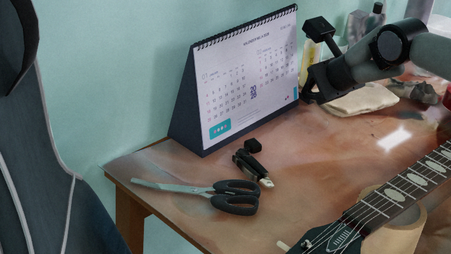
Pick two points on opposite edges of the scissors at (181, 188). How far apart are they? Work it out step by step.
Real span ≈ 19.1 cm
Edges: (130, 181), (258, 200)
Apparent span = √((258 − 130)² + (200 − 181)²) = 129 px
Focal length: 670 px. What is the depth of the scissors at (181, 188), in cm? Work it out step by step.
Depth = focal length × real span / apparent span = 670 × 19.1 / 129 = 99.2 cm
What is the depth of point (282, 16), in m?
1.128
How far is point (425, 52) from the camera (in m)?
0.967
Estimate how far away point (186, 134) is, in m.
1.074
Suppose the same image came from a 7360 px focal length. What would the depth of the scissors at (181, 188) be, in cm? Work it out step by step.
Depth = focal length × real span / apparent span = 7360 × 19.1 / 129 = 1089.7 cm
